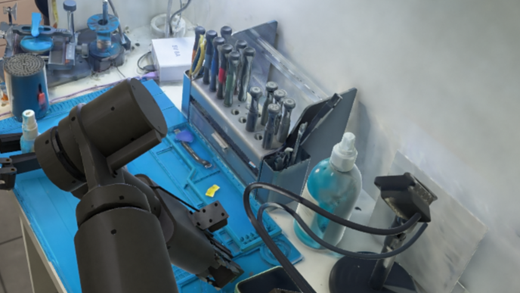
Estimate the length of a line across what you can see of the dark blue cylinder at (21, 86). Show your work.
Physical size ≈ 6.1 cm
Opposite edges: (6, 88), (46, 84)
Size in pixels = √((46 − 6)² + (88 − 84)²) = 40 px
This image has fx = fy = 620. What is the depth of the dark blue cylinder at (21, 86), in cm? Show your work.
Depth = focal length × physical size ÷ size in pixels = 620 × 6.1 ÷ 40 = 94.5 cm
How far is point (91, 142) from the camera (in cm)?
50.9
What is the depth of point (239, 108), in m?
0.962
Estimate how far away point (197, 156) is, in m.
0.997
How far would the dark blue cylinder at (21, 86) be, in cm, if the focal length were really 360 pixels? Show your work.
Depth = focal length × physical size ÷ size in pixels = 360 × 6.1 ÷ 40 = 54.9 cm
